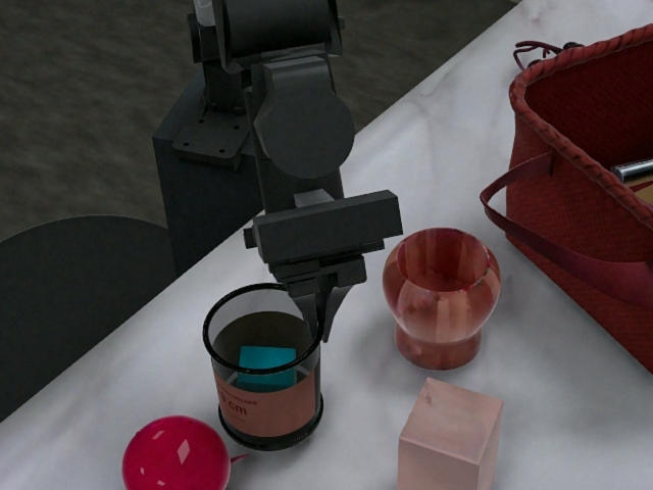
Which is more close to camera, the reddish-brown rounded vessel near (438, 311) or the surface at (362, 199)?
The surface at (362, 199).
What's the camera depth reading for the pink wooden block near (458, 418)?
Roughly 82.8 cm.
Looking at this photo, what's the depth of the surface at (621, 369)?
Roughly 98.6 cm.
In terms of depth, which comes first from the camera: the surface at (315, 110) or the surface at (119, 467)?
The surface at (315, 110).
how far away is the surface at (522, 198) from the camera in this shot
Roughly 103.1 cm.
